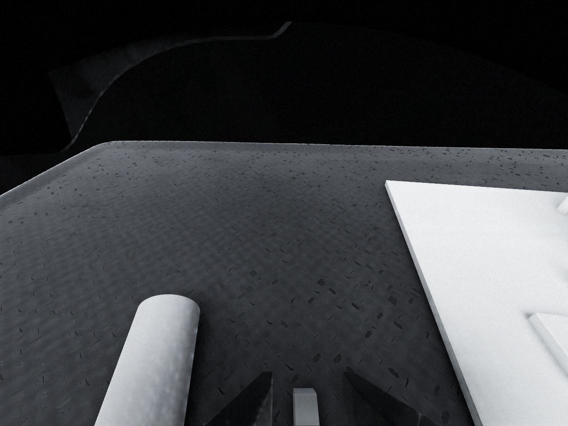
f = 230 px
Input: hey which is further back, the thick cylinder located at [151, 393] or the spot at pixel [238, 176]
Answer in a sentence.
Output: Between the thick cylinder located at [151, 393] and the spot at pixel [238, 176], the more distant from the lens is the spot at pixel [238, 176].
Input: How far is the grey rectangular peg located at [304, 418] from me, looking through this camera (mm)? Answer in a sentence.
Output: From the viewpoint of this photo, the grey rectangular peg located at [304, 418] is 88 mm away.
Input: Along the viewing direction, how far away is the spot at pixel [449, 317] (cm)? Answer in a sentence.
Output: From where the picture was taken, the spot at pixel [449, 317] is about 14.0 cm away.
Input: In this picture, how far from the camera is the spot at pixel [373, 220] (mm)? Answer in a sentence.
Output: Seen from the camera, the spot at pixel [373, 220] lies at a depth of 224 mm.
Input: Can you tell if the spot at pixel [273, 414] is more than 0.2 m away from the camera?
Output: no
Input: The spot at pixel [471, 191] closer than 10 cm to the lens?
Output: no
